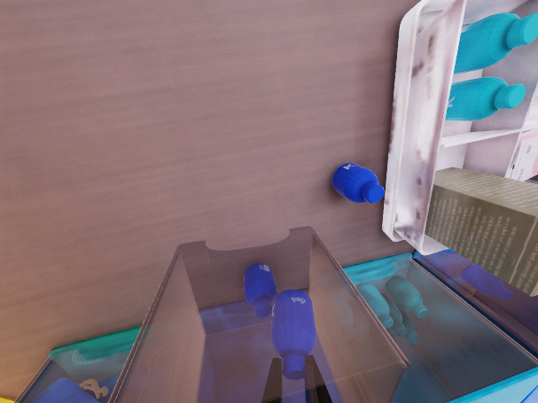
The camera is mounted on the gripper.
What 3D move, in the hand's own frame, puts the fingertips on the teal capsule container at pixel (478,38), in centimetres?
10.7 cm right, 18.7 cm up, 3.0 cm forward.
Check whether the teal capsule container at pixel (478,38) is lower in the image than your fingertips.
No.
